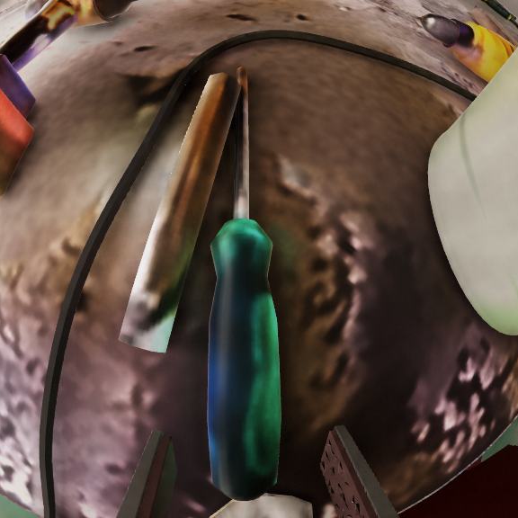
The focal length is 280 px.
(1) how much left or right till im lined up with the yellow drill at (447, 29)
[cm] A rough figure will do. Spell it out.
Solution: Twenty-one centimetres right
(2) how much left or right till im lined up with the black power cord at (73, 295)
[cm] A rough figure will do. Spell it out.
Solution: Eight centimetres left
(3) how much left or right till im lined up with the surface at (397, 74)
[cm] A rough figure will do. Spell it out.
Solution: Thirteen centimetres right
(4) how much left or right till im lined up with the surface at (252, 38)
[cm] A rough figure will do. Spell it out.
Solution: One centimetre right
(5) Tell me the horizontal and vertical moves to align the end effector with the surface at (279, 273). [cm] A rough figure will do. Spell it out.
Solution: Two centimetres right; five centimetres up
